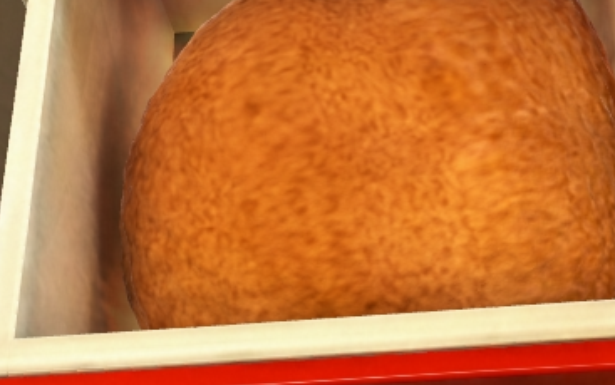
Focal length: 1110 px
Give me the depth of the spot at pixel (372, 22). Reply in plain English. 209 mm, roughly.
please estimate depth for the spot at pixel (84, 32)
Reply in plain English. The depth is 214 mm.
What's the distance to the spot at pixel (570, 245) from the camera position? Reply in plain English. 192 mm or so.
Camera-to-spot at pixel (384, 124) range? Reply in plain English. The camera is 197 mm from the spot at pixel (384, 124).
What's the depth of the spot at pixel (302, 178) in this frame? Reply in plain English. I'd estimate 195 mm.
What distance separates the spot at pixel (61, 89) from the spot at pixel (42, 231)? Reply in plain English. Just about 28 mm.
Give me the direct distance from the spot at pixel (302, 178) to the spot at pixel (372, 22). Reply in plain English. approx 36 mm
